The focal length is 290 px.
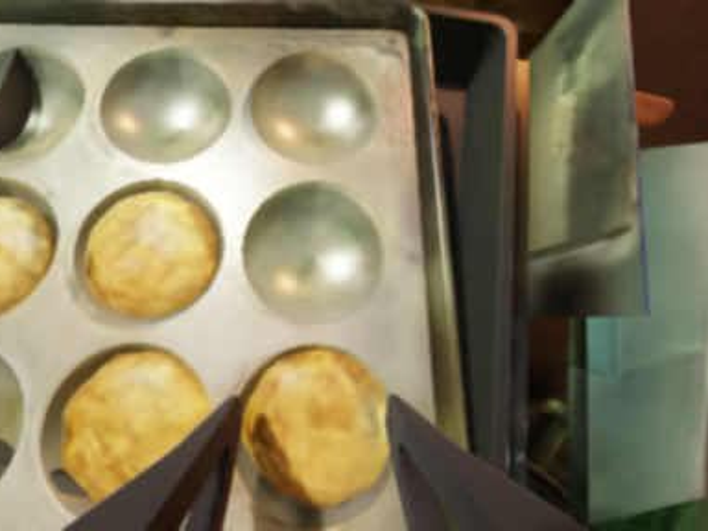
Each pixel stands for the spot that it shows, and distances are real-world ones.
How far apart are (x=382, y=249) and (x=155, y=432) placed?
0.115 m

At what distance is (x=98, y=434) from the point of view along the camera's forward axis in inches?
3.67

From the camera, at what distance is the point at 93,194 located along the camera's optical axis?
4.43 inches

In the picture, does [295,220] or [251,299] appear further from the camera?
[295,220]

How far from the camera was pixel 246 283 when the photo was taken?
116 millimetres

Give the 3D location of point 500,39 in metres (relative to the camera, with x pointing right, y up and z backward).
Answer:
(0.076, 0.124, -0.175)

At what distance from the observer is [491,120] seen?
17.0 centimetres

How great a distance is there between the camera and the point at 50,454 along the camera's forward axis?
9.3cm

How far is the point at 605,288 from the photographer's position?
0.512 feet

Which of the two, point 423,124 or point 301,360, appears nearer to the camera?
point 301,360

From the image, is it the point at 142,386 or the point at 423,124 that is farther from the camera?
the point at 423,124

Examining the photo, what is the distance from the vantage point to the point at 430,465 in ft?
0.238

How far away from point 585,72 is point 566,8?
0.190ft

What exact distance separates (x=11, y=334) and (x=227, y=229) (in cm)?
9.5

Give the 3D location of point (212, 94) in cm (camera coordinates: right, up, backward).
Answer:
(-7.6, 9.0, -14.4)

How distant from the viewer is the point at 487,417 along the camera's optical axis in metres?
0.130

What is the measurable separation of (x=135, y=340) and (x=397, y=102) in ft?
0.519

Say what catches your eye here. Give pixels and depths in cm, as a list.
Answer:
- thin rectangular panel (622, 271): 15.1 cm
- round yellow snack (286, 424): 10.6 cm
